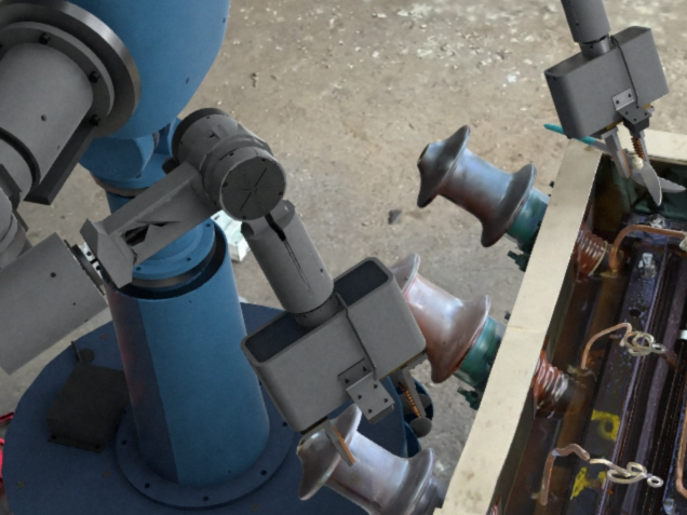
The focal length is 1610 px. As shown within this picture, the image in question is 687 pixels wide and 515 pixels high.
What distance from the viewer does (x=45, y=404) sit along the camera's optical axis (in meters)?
2.357

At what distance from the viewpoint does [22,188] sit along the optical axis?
1.463 m

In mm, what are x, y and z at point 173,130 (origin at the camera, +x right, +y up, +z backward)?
(-200, 150, -1905)

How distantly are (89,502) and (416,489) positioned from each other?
0.642 metres

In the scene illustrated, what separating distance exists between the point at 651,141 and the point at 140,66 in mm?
751

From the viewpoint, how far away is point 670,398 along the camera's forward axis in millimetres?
1904

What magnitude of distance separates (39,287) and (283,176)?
204mm

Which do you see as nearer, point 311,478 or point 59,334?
point 59,334

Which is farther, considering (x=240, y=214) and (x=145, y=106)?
(x=145, y=106)

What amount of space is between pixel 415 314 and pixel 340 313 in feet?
1.935

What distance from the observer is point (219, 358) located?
6.805 ft

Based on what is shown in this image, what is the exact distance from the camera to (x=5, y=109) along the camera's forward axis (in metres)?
1.468

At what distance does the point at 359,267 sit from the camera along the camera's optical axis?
1.361 meters

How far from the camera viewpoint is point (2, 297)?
1.223 meters

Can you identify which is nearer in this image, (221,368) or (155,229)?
(155,229)

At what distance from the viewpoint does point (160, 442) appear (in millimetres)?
2173

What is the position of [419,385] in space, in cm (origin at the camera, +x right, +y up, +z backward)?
(11.7, -19.7, -246.3)
